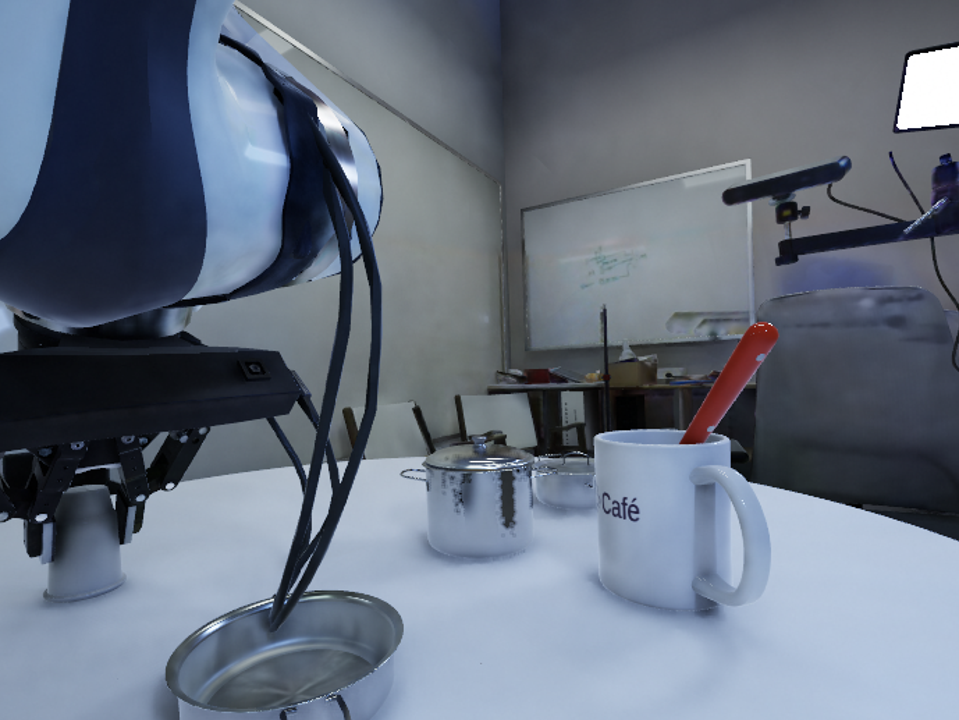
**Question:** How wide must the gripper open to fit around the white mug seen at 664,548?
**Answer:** 98 millimetres

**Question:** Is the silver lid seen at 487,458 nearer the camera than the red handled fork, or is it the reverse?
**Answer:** the red handled fork

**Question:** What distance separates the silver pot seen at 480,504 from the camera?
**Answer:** 379 millimetres

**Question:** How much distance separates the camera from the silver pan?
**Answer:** 267 millimetres

